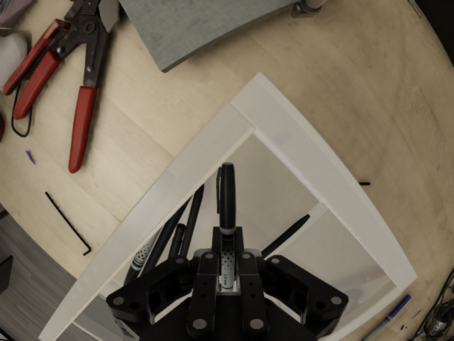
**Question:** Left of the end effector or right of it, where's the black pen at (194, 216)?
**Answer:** Relative to my fingers, the black pen at (194, 216) is on my left.

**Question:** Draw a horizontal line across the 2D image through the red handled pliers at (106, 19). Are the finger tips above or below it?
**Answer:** In the 2D image, the finger tips are below the red handled pliers at (106, 19).

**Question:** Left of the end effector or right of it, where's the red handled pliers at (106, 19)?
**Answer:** Relative to my fingers, the red handled pliers at (106, 19) is on my left.

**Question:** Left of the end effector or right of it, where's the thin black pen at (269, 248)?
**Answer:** Relative to my fingers, the thin black pen at (269, 248) is on my right.

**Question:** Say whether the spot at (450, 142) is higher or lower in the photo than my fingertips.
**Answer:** The spot at (450, 142) is higher in the photo.

